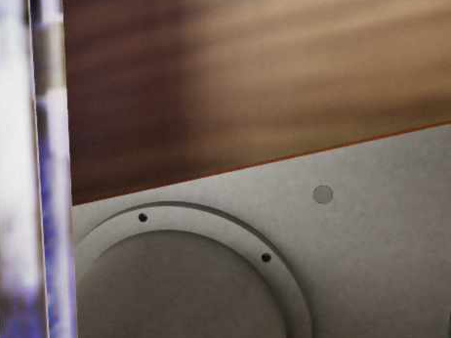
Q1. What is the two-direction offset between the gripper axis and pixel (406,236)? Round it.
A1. right: 16 centimetres; down: 13 centimetres

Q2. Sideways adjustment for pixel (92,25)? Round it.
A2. left: 1 centimetre

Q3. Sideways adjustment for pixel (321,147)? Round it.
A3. right: 3 centimetres

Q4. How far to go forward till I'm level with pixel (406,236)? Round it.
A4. about 38 centimetres

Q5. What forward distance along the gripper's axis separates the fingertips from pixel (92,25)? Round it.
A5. about 7 centimetres

